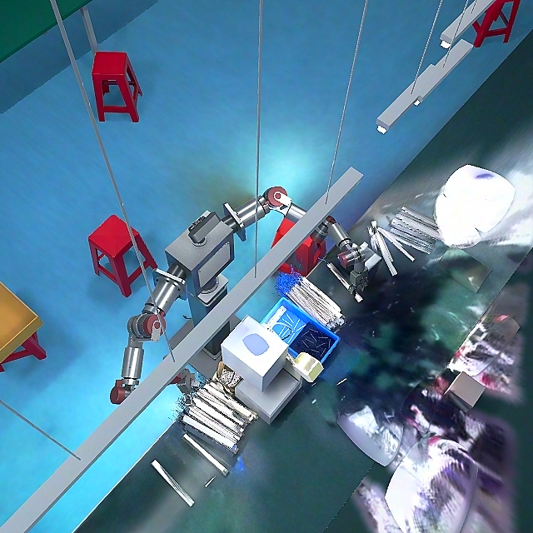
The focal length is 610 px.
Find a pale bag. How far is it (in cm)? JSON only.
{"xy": [423, 490], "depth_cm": 270.4}
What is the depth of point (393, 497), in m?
2.714
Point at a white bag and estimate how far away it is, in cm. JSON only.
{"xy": [447, 216], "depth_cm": 338.7}
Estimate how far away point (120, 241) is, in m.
3.613
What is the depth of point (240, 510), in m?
2.691
